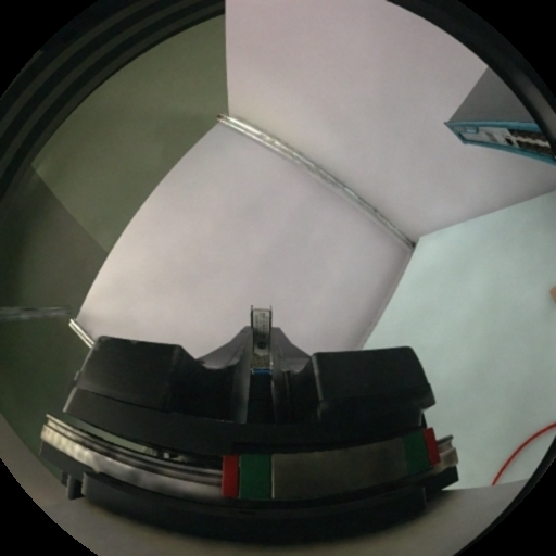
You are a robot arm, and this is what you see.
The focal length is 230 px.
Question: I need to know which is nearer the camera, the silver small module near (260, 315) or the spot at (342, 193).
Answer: The silver small module near (260, 315)

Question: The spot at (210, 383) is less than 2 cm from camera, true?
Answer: No

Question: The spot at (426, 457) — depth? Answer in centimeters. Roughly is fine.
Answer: 2 cm

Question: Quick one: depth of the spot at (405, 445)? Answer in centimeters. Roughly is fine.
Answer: 2 cm

